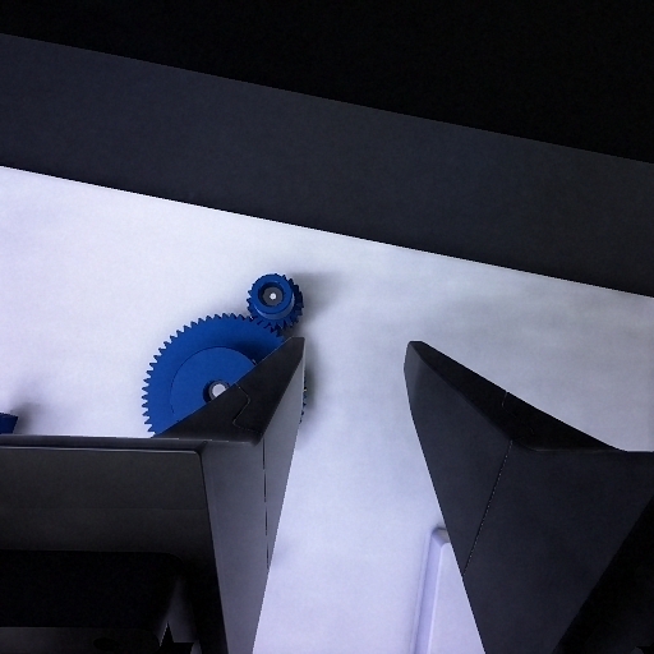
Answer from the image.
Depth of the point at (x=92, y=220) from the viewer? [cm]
approx. 16.4 centimeters

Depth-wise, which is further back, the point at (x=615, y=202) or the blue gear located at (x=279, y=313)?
the point at (x=615, y=202)

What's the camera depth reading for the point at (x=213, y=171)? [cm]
approx. 17.7 centimeters

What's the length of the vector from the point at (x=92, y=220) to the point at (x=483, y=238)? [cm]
approx. 17.7 centimeters

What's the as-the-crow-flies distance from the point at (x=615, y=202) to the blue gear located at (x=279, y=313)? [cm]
approx. 17.1 centimeters

